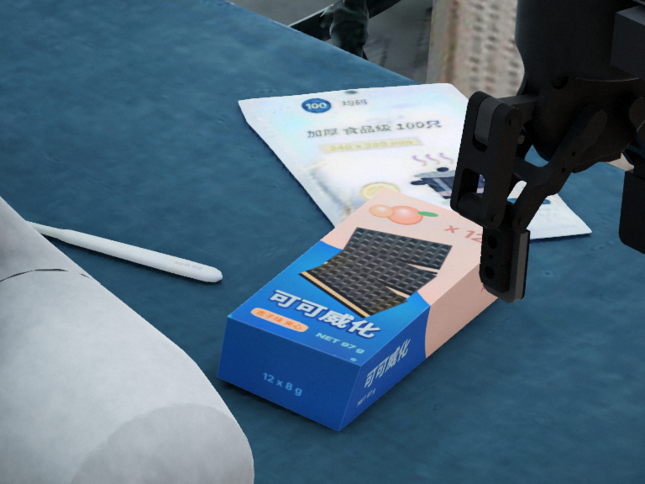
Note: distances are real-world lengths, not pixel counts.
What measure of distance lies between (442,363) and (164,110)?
41.1 cm

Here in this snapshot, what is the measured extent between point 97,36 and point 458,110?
0.996 ft

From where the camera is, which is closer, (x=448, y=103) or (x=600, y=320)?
(x=600, y=320)

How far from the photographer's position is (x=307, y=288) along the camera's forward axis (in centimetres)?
213.9

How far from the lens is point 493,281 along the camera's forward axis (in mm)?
1579

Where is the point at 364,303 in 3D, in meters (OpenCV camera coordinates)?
(0.026, 0.039, 2.129)

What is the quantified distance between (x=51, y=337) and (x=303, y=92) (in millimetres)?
1195

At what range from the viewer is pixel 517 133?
1537 mm

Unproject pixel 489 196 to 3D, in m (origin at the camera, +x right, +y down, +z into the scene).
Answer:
(0.076, -0.021, 1.540)

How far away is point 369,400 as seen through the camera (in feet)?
6.90

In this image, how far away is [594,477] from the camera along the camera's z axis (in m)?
2.05

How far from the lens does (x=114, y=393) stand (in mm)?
1315

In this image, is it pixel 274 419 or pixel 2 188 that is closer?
pixel 274 419

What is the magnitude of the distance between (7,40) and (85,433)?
4.271ft

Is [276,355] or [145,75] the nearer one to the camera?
[276,355]

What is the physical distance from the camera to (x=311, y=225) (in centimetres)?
232.8

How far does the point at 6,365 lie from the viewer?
1.34 metres
